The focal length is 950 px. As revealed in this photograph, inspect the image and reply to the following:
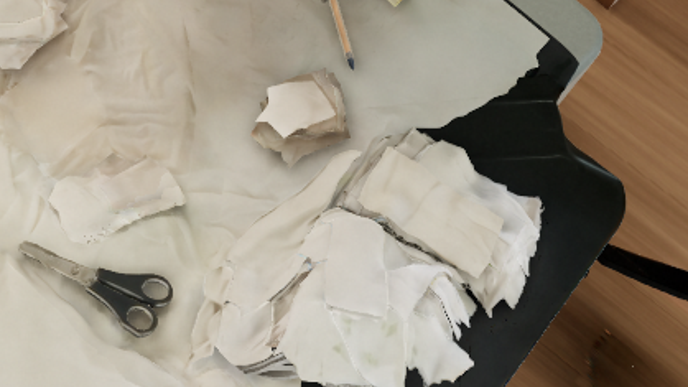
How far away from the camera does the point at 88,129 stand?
0.838 meters

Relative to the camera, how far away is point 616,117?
178.1 centimetres

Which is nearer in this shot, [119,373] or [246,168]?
[119,373]

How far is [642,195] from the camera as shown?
5.673 feet

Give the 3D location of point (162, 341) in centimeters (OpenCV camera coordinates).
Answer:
(-14.8, 12.0, 76.3)

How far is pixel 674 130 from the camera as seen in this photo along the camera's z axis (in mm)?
1789

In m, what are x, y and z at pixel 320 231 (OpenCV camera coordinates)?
(-0.020, 0.032, 0.794)

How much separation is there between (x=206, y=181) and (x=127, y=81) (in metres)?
0.121

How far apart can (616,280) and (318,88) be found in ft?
3.162

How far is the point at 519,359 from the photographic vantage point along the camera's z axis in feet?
2.701

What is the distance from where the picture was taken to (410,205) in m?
0.828

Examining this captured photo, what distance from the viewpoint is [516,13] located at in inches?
37.47

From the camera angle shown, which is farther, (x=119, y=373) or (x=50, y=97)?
(x=50, y=97)

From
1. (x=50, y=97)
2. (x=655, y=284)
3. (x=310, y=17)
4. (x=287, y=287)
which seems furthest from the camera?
(x=655, y=284)

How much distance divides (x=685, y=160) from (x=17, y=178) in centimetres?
132.6

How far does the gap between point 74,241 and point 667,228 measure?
1230 millimetres

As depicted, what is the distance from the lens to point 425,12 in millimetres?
936
